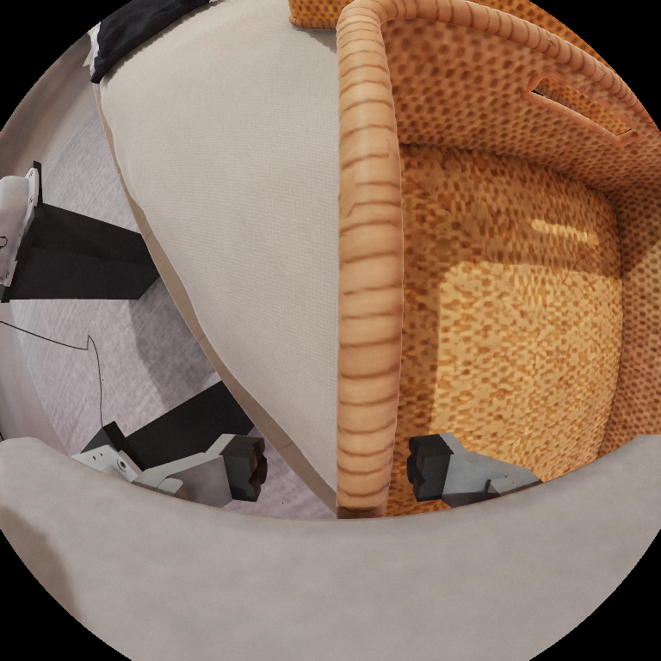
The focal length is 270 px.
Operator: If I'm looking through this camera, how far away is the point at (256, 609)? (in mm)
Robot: 17 millimetres
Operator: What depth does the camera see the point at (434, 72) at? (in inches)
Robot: 3.1 inches
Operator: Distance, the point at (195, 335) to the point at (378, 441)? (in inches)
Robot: 17.0 inches
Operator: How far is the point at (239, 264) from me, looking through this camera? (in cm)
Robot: 20.2 centimetres
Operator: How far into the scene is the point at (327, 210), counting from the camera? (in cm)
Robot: 17.7 centimetres
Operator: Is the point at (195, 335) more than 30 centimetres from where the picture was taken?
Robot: Yes
